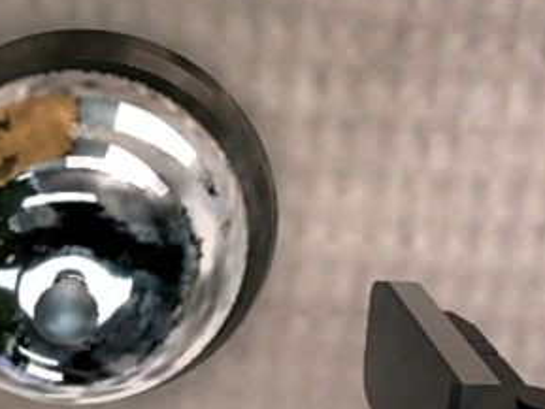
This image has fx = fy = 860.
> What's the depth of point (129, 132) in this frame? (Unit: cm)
15.2
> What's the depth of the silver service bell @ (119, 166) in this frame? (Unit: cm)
14.7
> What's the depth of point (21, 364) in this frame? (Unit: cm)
15.1
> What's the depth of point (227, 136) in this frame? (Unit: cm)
17.3
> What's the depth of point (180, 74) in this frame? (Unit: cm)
16.9
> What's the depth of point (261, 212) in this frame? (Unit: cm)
18.0
